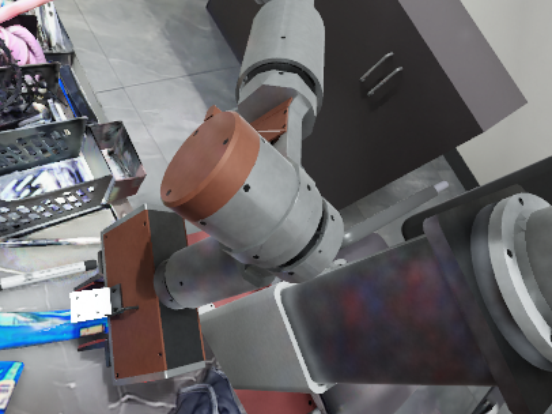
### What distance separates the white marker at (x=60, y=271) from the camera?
about 0.457m

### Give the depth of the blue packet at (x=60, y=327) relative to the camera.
about 0.429m

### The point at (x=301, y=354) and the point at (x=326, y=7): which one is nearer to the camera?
the point at (x=301, y=354)

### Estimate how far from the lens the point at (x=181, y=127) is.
about 1.555m

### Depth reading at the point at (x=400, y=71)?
about 1.321m

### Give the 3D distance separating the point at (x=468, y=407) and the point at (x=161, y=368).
about 1.977m

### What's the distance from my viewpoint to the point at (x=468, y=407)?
about 1.809m

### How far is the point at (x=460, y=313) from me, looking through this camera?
about 0.297m

